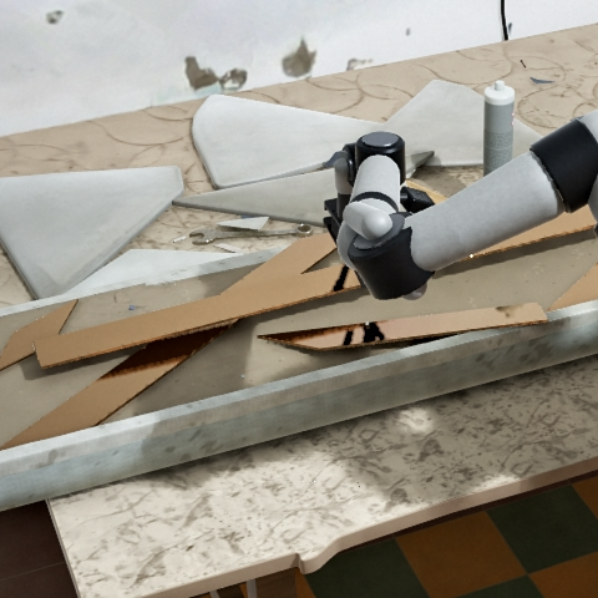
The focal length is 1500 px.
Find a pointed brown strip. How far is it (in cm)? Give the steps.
Position in the image: (477, 319)
Endpoints: (284, 343), (543, 311)
Size in pixels = √((543 − 284)² + (343 − 311)²) = 261 px
True size ≈ 35.5 cm
Distance from the camera = focal length × true size / size in pixels = 1500 × 35.5 / 261 = 204.0 cm
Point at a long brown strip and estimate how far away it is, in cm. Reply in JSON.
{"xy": [150, 323], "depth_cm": 201.7}
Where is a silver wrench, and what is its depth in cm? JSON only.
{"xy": [212, 236], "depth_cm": 236.2}
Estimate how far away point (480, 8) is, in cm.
293.8
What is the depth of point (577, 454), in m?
1.953
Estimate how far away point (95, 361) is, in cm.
199.6
